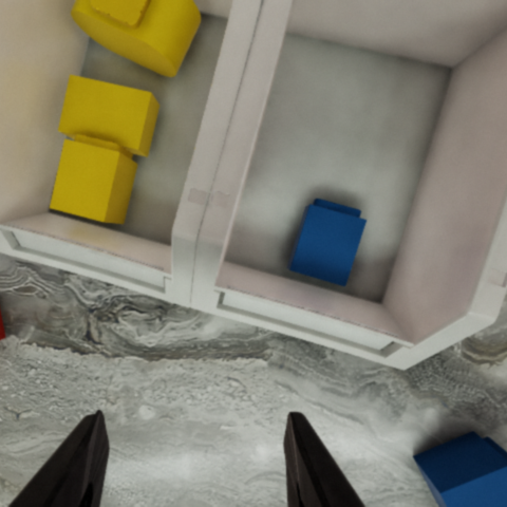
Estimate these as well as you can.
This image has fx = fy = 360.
### Robot: what's my move to the blue toy brick seen at (327,224) in my own frame, on all axes, in centimeters? Answer in JSON. Positive means right and down and forward.
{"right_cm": 6.9, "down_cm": -0.7, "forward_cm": 11.9}

### Tell me whether the jaws would still fall short of the yellow toy brick seen at (107,101) once pushed 6 cm along their axis. Answer in JSON.
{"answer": true}

### Estimate the distance from the fingertips to point (117,459). I need it in centimeters. Answer in JSON.
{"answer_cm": 17.7}

